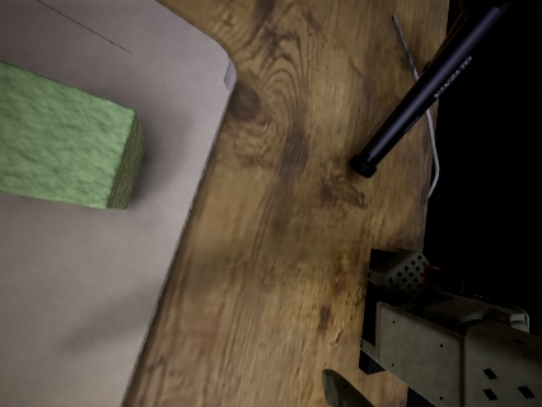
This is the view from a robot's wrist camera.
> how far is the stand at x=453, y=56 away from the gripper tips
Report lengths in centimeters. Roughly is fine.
20 centimeters
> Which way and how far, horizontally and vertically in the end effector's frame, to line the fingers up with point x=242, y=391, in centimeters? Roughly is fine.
3 centimeters left; 3 centimeters down
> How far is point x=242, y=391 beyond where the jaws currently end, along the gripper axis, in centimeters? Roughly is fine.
3 centimeters
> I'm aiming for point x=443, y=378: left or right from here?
right
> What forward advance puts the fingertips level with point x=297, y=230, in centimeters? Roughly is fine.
5 centimeters
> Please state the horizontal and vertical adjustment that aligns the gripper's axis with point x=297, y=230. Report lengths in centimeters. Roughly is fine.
1 centimeter right; 6 centimeters up
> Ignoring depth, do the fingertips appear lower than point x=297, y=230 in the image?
yes
